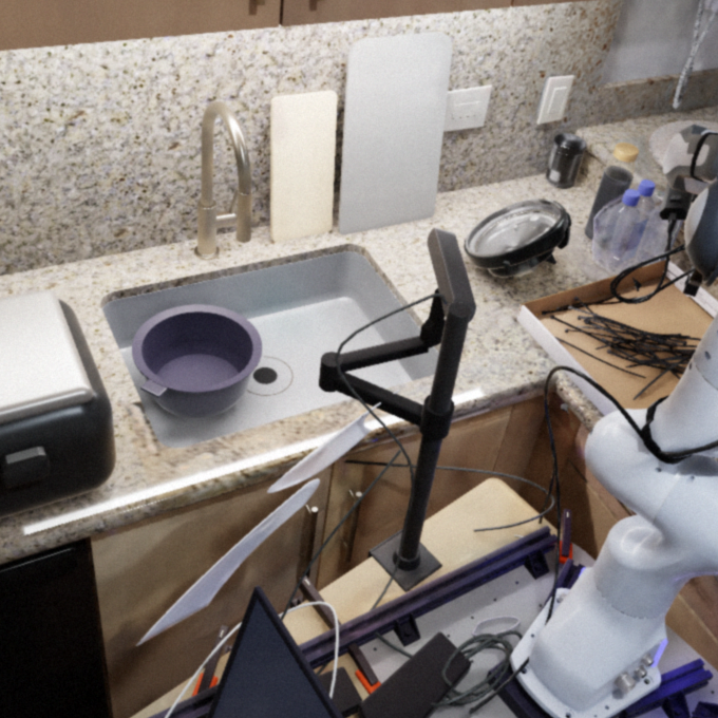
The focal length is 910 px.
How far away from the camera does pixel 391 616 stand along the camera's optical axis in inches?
53.35

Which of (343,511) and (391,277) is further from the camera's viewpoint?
(391,277)

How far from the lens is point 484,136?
203.8 cm

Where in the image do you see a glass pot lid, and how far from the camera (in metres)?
[539,224], 1.889 metres

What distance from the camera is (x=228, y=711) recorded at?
1132mm

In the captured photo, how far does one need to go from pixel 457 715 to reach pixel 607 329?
0.799m

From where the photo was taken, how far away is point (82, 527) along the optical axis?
1354mm

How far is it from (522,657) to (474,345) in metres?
0.614

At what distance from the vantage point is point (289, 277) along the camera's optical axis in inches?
74.90

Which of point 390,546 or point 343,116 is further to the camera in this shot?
point 343,116

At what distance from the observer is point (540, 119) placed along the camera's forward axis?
6.798 feet

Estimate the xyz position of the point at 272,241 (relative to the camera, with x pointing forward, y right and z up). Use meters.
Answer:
(1.891, -0.178, 0.246)

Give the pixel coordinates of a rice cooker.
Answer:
(0, 438)

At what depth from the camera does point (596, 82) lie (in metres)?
2.083

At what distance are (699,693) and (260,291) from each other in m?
1.086

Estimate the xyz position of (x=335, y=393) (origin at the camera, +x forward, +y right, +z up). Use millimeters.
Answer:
(1799, -46, -66)

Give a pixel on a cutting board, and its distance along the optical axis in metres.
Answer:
(384,78), 1.778 metres

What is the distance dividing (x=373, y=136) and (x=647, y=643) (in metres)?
1.088

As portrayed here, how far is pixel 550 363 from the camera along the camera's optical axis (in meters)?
1.709

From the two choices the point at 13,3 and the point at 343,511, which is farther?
the point at 343,511
